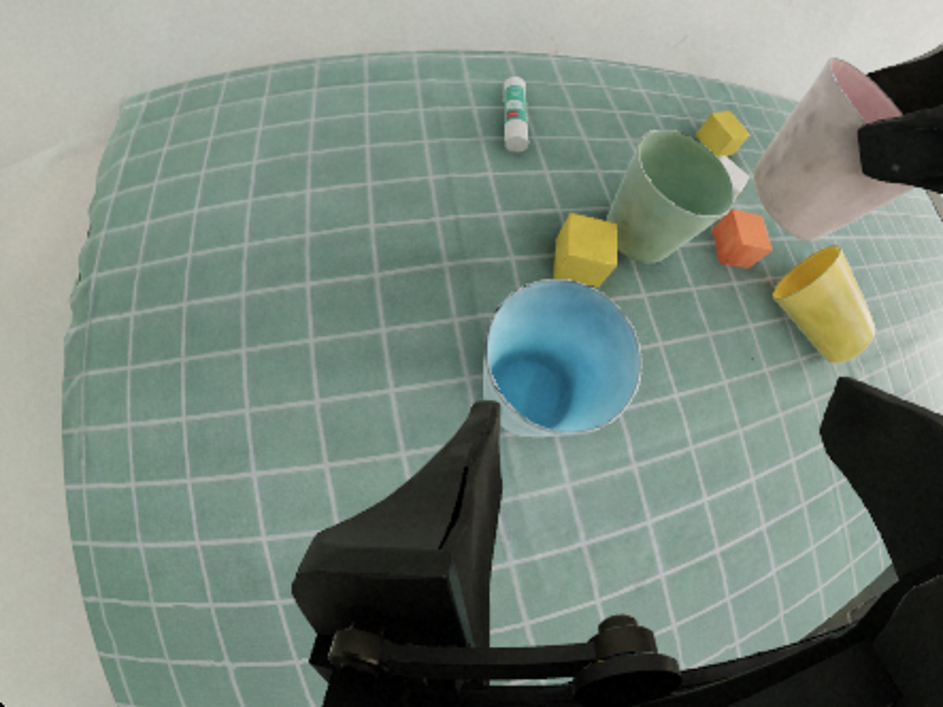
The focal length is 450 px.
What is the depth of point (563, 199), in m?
0.347
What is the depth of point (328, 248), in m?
0.285
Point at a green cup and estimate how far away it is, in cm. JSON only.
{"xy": [671, 216], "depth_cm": 26.9}
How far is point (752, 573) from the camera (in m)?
0.268
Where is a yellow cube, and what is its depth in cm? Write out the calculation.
Position in the image: (592, 265)
Edge pixels: (555, 243), (617, 256)
Size in pixels = √((617 - 555)² + (256 - 243)²) = 63 px
True size ≈ 4.5 cm
Depth = focal length · true size / size in pixels = 450 · 4.5 / 63 = 32.1 cm
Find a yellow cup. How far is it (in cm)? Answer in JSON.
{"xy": [829, 294], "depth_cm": 30.4}
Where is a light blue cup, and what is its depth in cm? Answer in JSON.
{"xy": [550, 386], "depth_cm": 28.4}
